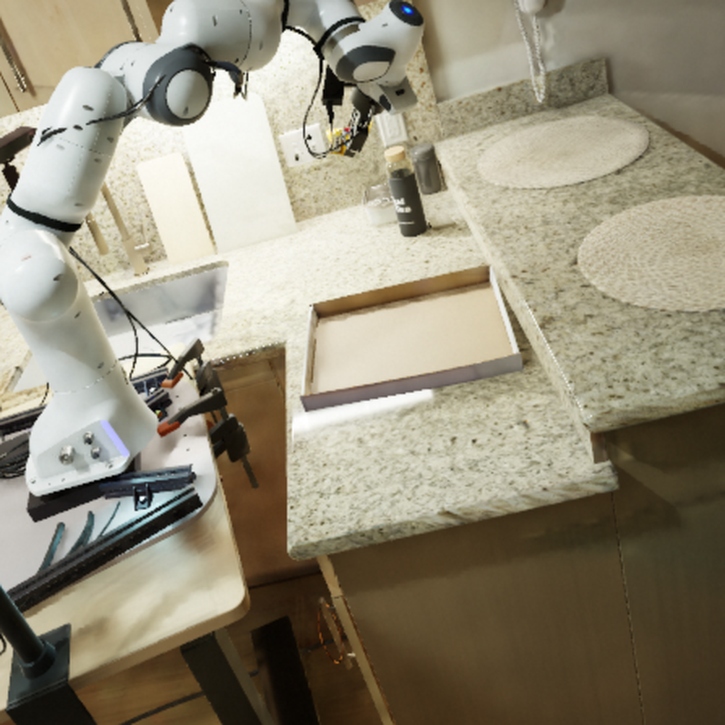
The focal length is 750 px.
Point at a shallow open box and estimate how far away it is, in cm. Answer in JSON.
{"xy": [346, 351], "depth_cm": 154.3}
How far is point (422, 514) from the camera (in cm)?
112.4
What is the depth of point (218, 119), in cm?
202.0
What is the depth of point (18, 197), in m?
1.062
